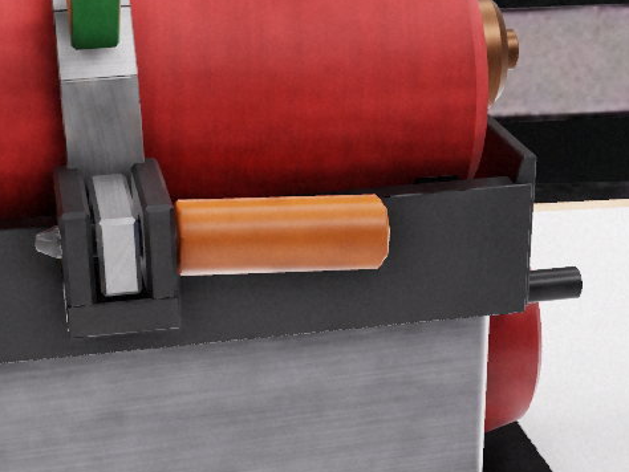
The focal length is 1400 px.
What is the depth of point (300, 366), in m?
0.33
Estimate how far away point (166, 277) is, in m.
0.27
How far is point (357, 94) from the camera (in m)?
0.30
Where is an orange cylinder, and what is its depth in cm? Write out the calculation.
Location: (222, 245)
Opposite edges: (280, 197), (283, 271)
Span in the image = √((283 − 280)² + (271 − 197)²) = 74 px
True span ≈ 1.5 cm
Distance = focal length × true span / span in the image = 1400 × 1.5 / 74 = 28.4 cm
